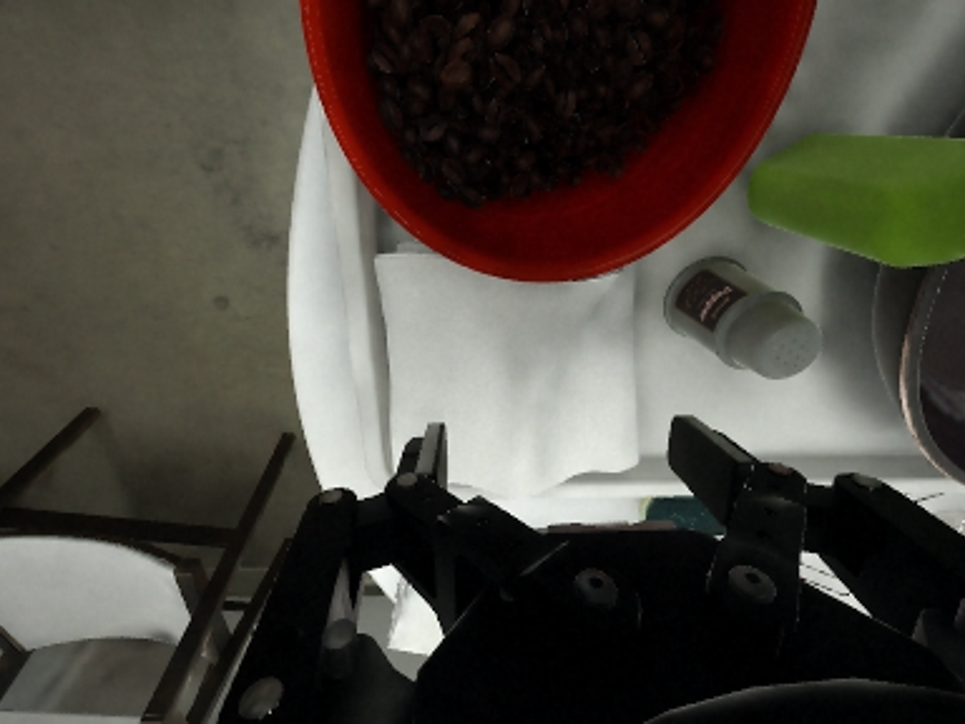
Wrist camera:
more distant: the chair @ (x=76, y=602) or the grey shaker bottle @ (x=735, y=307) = The chair.
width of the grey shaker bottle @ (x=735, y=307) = 3.9 cm.
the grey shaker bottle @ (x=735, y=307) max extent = 7.6 cm.
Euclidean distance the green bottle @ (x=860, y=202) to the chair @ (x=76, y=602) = 136.9 cm.
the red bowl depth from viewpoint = 17.3 cm.
